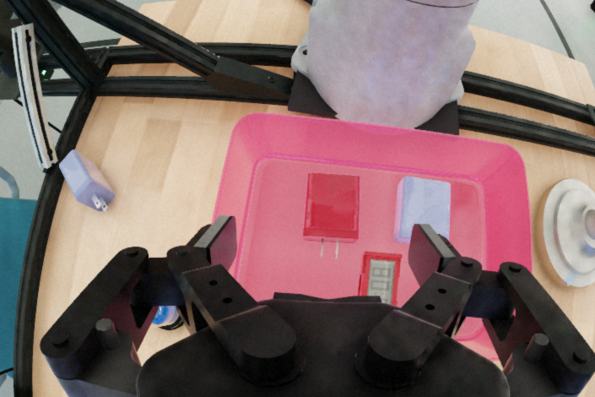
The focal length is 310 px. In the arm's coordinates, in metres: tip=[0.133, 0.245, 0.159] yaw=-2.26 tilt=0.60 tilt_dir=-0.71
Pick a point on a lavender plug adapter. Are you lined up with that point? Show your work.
Lavender plug adapter: pixel (83, 182)
Spot straight below the gripper: (316, 259)
Gap right in the image ≈ -0.231 m
Gap up in the image ≈ 0.043 m
Image right, in the arm's axes = (cos(yaw), sin(yaw)) = (cos(-2.26), sin(-2.26)) = (-0.636, -0.772)
Image up, in the arm's axes = (-sin(yaw), cos(yaw)) = (0.772, -0.636)
Move = gap right × image right + gap up × image up = -0.231 × (-0.636, -0.772) + 0.043 × (0.772, -0.636) = (0.180, 0.151) m
Goal = tip + move = (0.133, 0.245) + (0.180, 0.151) = (0.313, 0.396) m
Distance to move = √(0.180² + 0.151²) = 0.235 m
Lined up (within 0.02 m)? 0.235 ≥ 0.02, so no
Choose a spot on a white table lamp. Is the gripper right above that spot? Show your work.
White table lamp: pixel (575, 247)
Spot straight below the gripper: (316, 259)
Gap right in the image ≈ 0.278 m
Gap up in the image ≈ 0.000 m
Image right, in the arm's axes = (cos(yaw), sin(yaw)) = (cos(-2.26), sin(-2.26)) = (-0.636, -0.772)
Image up, in the arm's axes = (-sin(yaw), cos(yaw)) = (0.772, -0.636)
Move = gap right × image right + gap up × image up = 0.278 × (-0.636, -0.772) + 0.000 × (0.772, -0.636) = (-0.177, -0.215) m
Goal = tip + move = (0.133, 0.245) + (-0.177, -0.215) = (-0.044, 0.030) m
Distance to move = √((-0.177)² + (-0.215)²) = 0.278 m
Lined up (within 0.02 m)? 0.278 ≥ 0.02, so no
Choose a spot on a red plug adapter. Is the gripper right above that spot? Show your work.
Red plug adapter: pixel (339, 205)
Spot straight below the gripper: (316, 259)
Gap right in the image ≈ 0.017 m
Gap up in the image ≈ 0.042 m
Image right, in the arm's axes = (cos(yaw), sin(yaw)) = (cos(-2.26), sin(-2.26)) = (-0.636, -0.772)
Image up, in the arm's axes = (-sin(yaw), cos(yaw)) = (0.772, -0.636)
Move = gap right × image right + gap up × image up = 0.017 × (-0.636, -0.772) + 0.042 × (0.772, -0.636) = (0.022, -0.040) m
Goal = tip + move = (0.133, 0.245) + (0.022, -0.040) = (0.155, 0.205) m
Distance to move = √(0.022² + (-0.040)²) = 0.046 m
Lined up (within 0.02 m)? 0.046 ≥ 0.02, so no
